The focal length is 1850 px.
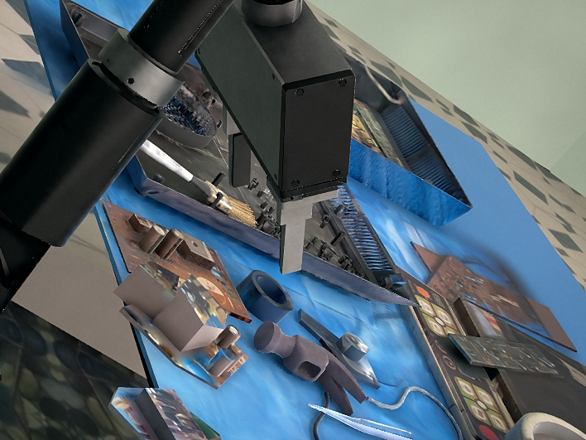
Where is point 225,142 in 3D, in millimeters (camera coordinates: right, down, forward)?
(-69, -80, 1903)

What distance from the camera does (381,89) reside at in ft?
7.889

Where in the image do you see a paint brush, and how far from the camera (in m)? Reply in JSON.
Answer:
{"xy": [233, 205], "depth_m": 1.731}

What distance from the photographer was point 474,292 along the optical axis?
2.102m

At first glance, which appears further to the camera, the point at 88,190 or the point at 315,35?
the point at 315,35

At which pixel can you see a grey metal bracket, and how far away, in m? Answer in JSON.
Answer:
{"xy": [362, 370], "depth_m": 1.688}

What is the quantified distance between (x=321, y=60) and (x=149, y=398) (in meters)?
0.368

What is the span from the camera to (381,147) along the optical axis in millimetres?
2285

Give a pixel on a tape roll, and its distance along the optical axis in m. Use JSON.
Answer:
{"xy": [261, 300], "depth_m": 1.626}

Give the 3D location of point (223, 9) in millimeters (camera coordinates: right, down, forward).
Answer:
(-38, -115, 1012)

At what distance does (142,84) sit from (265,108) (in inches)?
4.31

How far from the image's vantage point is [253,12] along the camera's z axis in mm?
1094

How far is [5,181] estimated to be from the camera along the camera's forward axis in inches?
40.44

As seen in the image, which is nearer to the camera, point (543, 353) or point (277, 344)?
point (277, 344)

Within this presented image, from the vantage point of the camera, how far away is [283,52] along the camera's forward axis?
3.535ft

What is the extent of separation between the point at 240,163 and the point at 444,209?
973mm

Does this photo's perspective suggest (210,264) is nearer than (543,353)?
Yes

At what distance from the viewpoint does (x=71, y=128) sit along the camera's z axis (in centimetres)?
101.2

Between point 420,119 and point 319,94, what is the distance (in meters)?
1.303

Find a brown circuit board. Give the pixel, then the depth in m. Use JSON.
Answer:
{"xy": [454, 284], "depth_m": 2.074}

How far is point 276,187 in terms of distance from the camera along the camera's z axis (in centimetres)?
110.8
